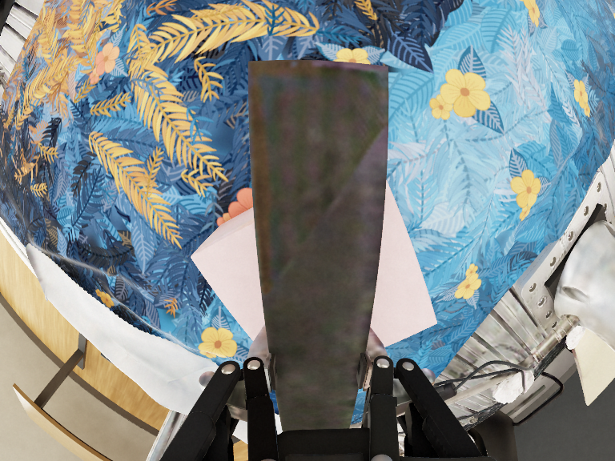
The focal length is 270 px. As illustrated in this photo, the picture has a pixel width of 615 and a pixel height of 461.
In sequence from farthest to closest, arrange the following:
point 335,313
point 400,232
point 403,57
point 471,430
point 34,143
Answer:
point 471,430, point 34,143, point 403,57, point 400,232, point 335,313

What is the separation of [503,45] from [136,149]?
0.377 m

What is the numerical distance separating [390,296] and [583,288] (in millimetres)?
288

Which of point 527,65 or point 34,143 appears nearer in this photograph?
point 527,65

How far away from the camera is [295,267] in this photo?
0.104 meters

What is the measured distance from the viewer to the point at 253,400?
0.261ft

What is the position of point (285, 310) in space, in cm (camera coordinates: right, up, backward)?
(-0.9, -3.4, -11.1)

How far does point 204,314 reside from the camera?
0.281 metres

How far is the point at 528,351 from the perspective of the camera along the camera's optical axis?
33.2 centimetres

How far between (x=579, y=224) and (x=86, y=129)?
0.620m

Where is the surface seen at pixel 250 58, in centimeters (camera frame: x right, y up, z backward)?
(-5.0, 15.0, -19.6)

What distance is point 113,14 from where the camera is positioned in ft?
0.548

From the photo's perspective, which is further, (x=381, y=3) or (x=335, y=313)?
(x=381, y=3)

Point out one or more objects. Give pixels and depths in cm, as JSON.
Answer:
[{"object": "long black block", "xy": [324, 128], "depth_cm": 8.6}]

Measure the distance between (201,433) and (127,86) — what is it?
0.959ft

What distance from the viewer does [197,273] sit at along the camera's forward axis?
266mm

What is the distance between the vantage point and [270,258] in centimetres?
10.3

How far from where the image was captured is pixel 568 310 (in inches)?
8.79
